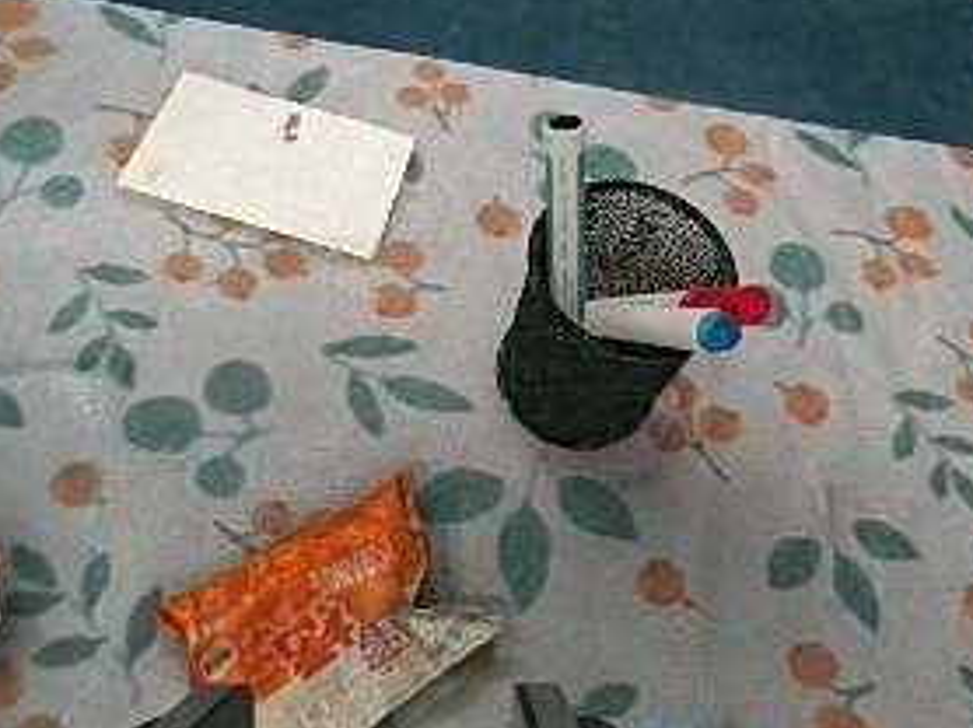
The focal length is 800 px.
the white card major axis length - 14.1 centimeters.
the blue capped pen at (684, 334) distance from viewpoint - 29.6 centimeters.
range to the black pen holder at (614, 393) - 34.5 centimeters.
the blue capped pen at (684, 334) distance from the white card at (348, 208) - 22.0 centimeters.
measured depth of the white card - 43.8 centimeters.
